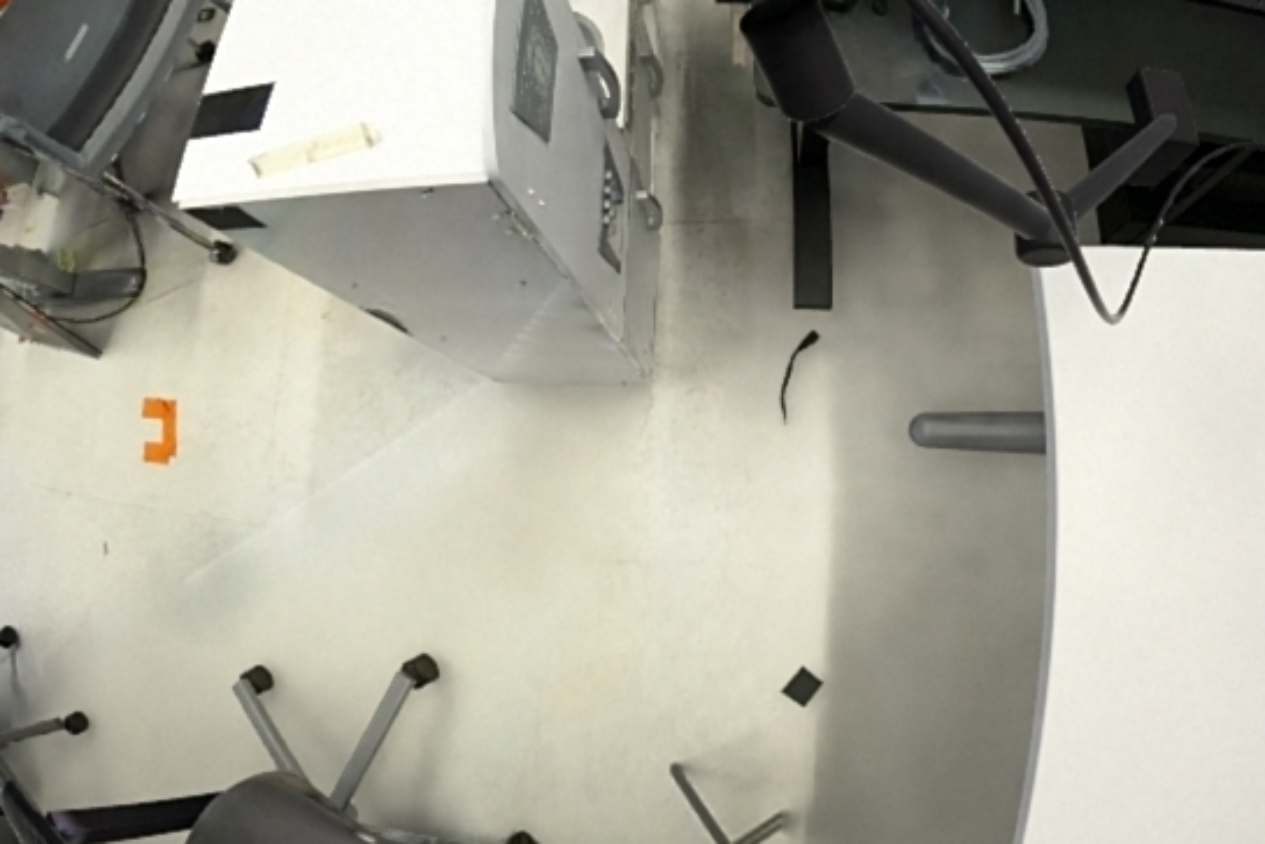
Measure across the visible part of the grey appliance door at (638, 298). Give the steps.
Actual size ≈ 25.1 cm
Endpoints: (635, 367), (645, 190)
Size in pixels = sqrt((645 - 635)^2 + (367 - 190)^2) = 177 px
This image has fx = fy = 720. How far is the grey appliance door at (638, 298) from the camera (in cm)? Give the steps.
Distance = focal length * actual size / size in pixels = 720 * 25.1 / 177 = 102.1 cm
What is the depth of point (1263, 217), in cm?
68.3
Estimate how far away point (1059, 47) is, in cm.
51.2
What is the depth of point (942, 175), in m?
0.235
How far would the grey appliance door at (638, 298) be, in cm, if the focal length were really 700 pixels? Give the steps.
Distance = focal length * actual size / size in pixels = 700 * 25.1 / 177 = 99.3 cm
